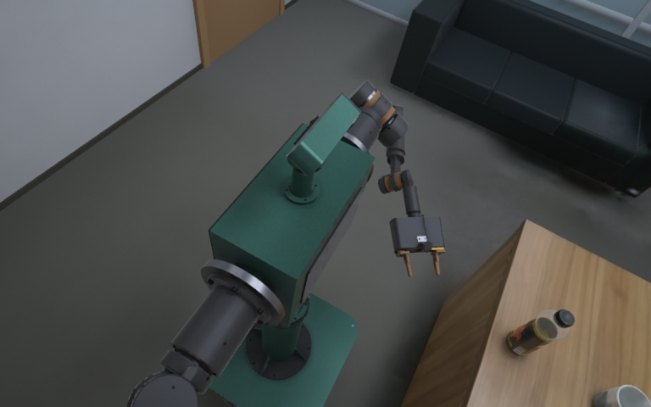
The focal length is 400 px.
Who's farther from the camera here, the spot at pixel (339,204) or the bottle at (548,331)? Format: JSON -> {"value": "bottle at (548,331)"}
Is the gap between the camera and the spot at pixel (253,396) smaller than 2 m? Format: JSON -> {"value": true}
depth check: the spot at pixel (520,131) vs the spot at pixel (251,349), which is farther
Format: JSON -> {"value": "spot at pixel (520,131)"}
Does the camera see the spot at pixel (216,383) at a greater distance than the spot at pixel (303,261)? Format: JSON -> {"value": true}
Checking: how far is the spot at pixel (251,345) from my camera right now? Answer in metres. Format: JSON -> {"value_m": 1.50}
